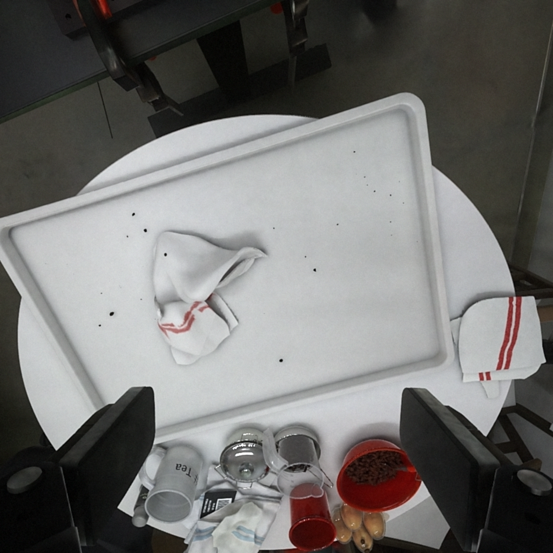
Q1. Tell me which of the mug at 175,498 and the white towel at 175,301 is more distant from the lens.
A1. The mug

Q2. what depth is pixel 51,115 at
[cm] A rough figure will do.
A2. 107 cm

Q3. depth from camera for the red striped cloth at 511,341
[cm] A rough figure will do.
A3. 55 cm

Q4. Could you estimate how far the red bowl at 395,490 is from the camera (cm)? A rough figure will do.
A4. 63 cm

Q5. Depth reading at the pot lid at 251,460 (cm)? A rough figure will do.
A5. 57 cm

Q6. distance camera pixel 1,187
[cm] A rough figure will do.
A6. 113 cm

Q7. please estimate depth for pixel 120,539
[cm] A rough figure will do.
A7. 98 cm

